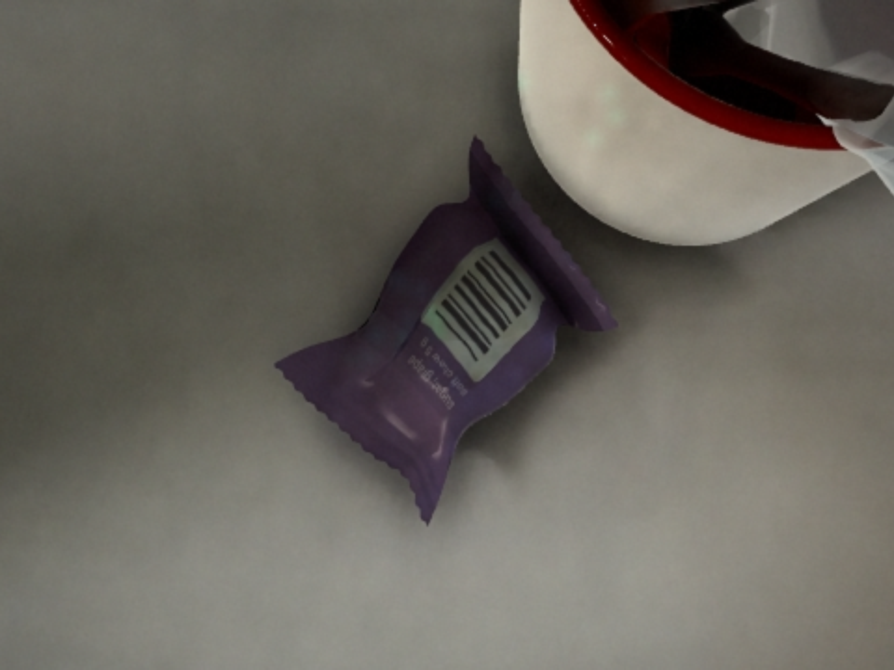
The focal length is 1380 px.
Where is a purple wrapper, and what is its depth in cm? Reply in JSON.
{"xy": [457, 332], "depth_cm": 28.2}
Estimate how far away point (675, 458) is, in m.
0.299
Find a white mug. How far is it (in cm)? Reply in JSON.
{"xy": [690, 183], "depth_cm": 23.6}
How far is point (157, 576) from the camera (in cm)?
28.6
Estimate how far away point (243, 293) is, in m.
0.296
